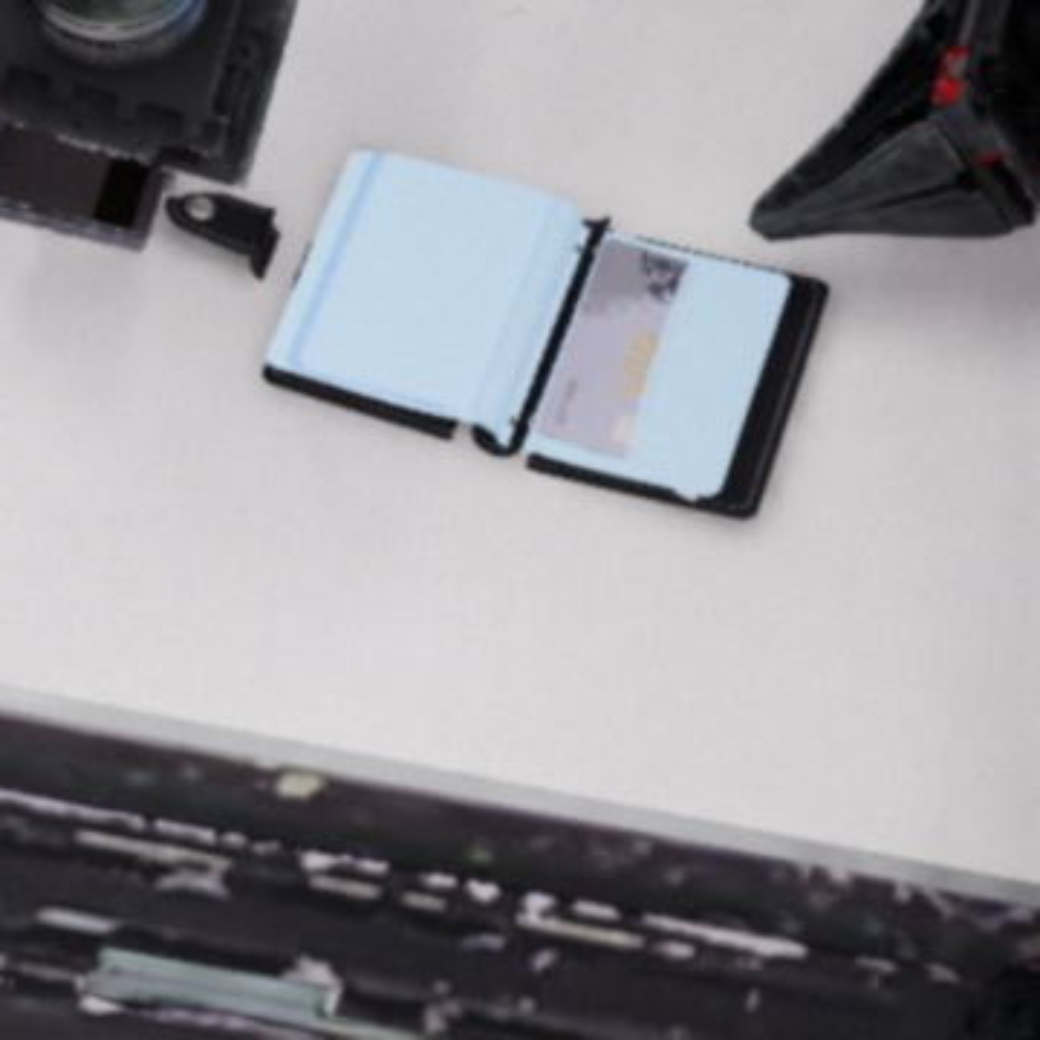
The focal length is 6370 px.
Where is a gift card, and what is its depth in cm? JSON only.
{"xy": [622, 284], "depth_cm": 202.7}
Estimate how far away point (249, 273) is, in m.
2.024
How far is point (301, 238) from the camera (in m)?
2.034
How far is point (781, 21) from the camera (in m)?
2.110
